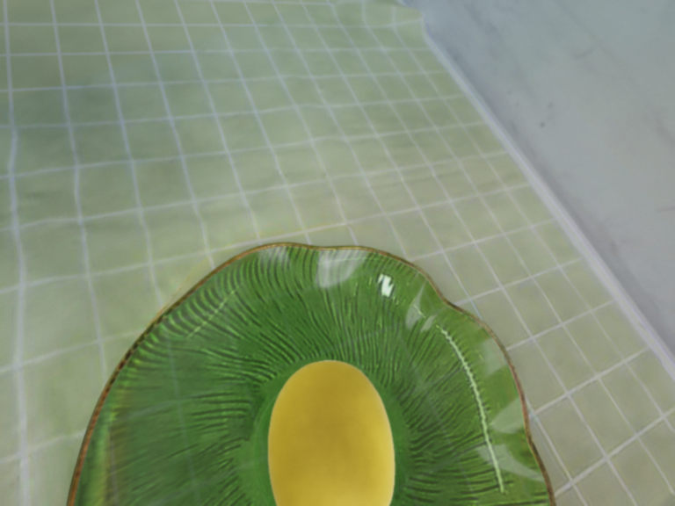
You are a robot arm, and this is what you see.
**Question:** Hey, which is nearer the camera, the spot at (x=564, y=59) or the yellow lemon at (x=339, y=407)?
**Answer:** the yellow lemon at (x=339, y=407)

**Question:** Depth estimate for the spot at (x=134, y=324), please. Round it. Spell it out.
**Answer:** twenty-one centimetres

**Question:** Identify the one closer to the camera: the spot at (x=268, y=31) or the spot at (x=546, y=292).
**Answer:** the spot at (x=546, y=292)

**Question:** i need the depth for the spot at (x=489, y=249)
Round it. Spell it out.
**Answer:** thirty centimetres

**Question:** What's the camera's distance to the spot at (x=670, y=189)? Round it. Spell it out.
**Answer:** twenty-six centimetres

